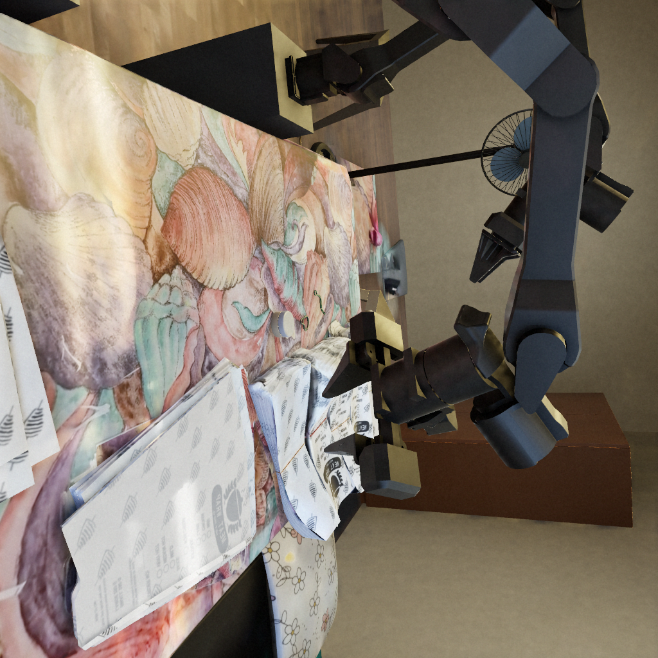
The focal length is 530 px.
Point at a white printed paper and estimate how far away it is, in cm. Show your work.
Pixel: (26, 382)
Edges: (8, 258), (45, 458)
Apparent size = sqrt((45 - 8)^2 + (458 - 258)^2) = 203 px
Real size ≈ 14.9 cm
Depth = focal length * real size / apparent size = 530 * 14.9 / 203 = 38.9 cm
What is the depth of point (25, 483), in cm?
38.1
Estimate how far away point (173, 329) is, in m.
0.565
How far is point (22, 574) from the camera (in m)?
0.390
